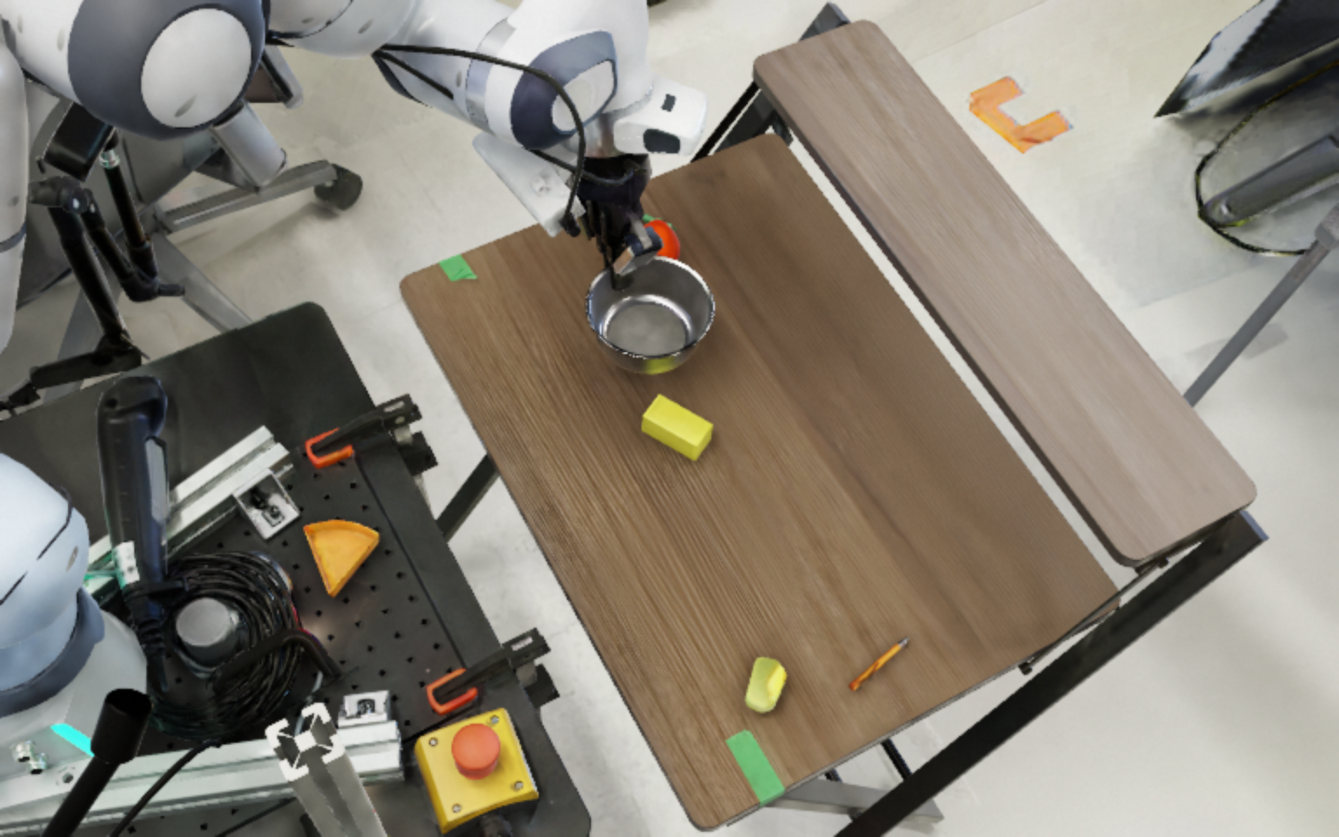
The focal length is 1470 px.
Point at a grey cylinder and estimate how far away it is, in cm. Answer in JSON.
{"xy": [220, 628], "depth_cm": 120.0}
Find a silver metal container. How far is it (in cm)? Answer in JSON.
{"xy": [658, 307], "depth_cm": 141.3}
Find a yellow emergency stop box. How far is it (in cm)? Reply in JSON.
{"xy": [462, 754], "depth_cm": 113.1}
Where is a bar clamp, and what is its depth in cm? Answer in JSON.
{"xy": [537, 693], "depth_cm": 131.9}
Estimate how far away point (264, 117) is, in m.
2.486
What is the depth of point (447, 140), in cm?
248.4
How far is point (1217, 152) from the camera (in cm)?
257.0
